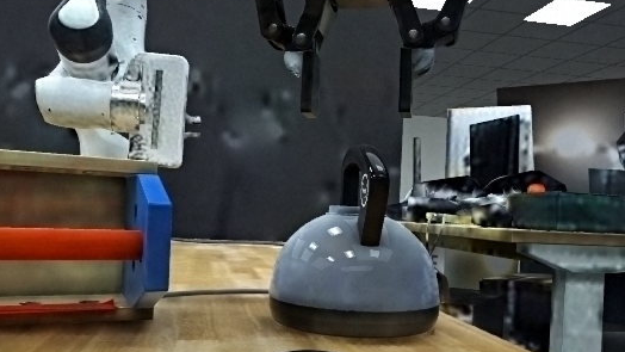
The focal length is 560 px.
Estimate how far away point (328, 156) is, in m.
2.237
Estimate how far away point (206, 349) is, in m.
0.347
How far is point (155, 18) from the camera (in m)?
2.104
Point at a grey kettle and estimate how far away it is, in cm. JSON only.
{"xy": [356, 295], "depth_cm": 38.9}
